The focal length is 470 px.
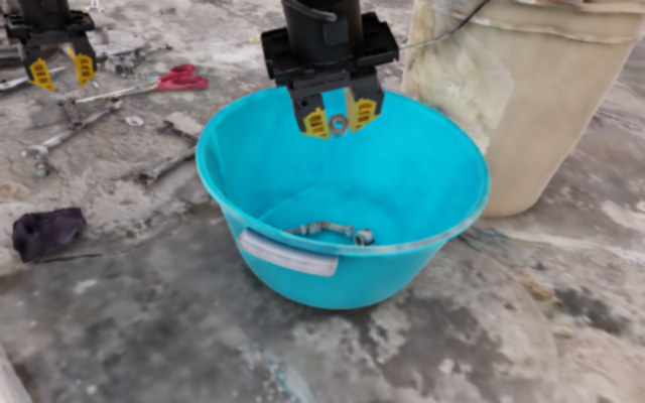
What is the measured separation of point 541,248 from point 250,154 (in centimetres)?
37.4

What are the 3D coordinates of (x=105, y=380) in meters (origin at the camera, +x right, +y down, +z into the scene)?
(-0.186, 0.153, 0.403)

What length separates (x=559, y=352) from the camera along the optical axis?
467mm

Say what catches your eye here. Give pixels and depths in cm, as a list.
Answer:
- dark purple cloth (34, 232): 50.7 cm
- red-handled scissors (169, 82): 80.2 cm
- bolt (332, 226): 55.9 cm
- long grey combination wrench (43, 151): 62.6 cm
- small grey nut (338, 131): 43.8 cm

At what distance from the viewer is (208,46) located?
0.953 metres

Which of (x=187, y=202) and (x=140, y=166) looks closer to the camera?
(x=187, y=202)

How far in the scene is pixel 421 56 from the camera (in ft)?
1.799

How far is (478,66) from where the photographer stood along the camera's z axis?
19.58 inches

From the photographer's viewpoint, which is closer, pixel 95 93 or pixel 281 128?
pixel 281 128

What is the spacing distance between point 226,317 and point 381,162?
273mm

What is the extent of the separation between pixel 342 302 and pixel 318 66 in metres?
0.220

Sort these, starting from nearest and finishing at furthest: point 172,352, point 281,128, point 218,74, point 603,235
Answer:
point 172,352
point 281,128
point 603,235
point 218,74

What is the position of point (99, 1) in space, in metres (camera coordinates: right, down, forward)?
(-0.516, -0.462, 1.088)

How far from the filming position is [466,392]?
0.423 metres

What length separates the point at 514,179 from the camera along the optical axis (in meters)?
0.575

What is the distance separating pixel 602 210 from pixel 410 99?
330 mm

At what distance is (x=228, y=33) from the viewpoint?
40.17 inches

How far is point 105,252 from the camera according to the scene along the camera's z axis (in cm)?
51.4
